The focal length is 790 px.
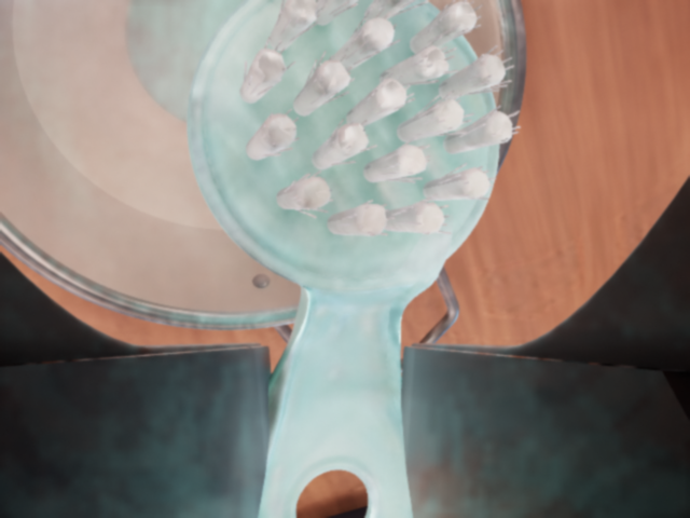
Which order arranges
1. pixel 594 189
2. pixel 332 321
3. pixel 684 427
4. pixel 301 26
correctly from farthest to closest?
pixel 594 189 → pixel 332 321 → pixel 301 26 → pixel 684 427

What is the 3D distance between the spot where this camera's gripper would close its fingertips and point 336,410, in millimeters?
9

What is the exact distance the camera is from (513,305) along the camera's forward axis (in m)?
0.207

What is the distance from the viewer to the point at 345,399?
124 mm

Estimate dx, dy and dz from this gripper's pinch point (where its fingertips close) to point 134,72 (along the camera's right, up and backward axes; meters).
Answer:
(-0.039, 0.053, -0.035)

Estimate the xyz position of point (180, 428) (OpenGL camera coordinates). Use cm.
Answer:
(-1.3, -1.4, -6.2)

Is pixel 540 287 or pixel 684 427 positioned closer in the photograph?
pixel 684 427

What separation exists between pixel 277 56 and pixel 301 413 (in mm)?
60

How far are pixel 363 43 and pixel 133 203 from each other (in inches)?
3.49

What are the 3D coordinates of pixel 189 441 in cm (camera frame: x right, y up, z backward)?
(-1.3, -1.5, -6.5)

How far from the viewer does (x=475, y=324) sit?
0.685 feet

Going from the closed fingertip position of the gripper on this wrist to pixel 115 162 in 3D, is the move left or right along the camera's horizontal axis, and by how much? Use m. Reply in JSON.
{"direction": "left", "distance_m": 0.044}

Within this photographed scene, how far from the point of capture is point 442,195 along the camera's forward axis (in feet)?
0.316

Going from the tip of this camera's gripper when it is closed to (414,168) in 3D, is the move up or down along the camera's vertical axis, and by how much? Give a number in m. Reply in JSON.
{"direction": "up", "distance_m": 0.027}

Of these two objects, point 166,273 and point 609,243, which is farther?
point 609,243

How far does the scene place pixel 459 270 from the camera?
0.197 m

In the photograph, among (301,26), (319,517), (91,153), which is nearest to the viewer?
(301,26)

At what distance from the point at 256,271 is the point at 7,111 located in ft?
0.184

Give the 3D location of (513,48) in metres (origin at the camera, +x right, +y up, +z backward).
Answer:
(0.028, 0.035, -0.130)

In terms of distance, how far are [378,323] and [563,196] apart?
0.091 metres

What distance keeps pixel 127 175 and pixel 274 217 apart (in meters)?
0.075

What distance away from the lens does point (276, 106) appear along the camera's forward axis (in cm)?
9.6

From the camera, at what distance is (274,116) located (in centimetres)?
8.2

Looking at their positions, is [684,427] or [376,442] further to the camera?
[376,442]

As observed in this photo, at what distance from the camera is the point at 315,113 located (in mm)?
98

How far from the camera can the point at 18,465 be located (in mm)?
34

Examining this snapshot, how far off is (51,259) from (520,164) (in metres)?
0.103
